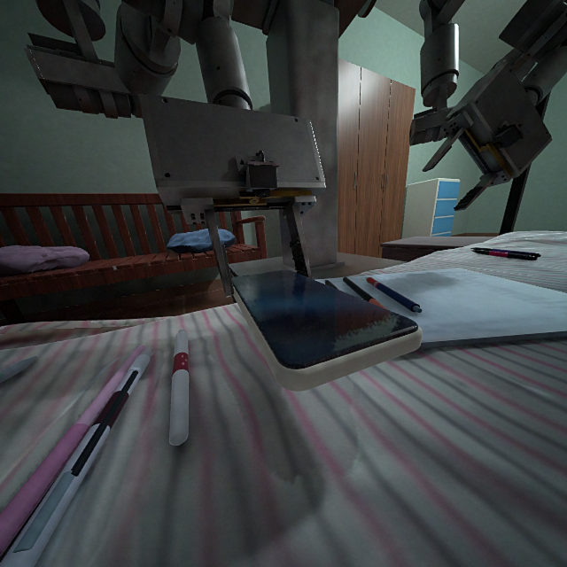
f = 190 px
Q: Could you work out the distance between the white pen near column 65, row 493 and the black phone near column 340, row 330 in inches? Leave out the unit.
A: 5.5
Q: Give me the range from the camera to the spot at column 173, row 290. In inches, please. Leave out the unit.
A: 69.7
Q: From where the camera is, is the navy pen near column 400, row 300 the more distant one compared to the black phone near column 340, row 330?
A: Yes
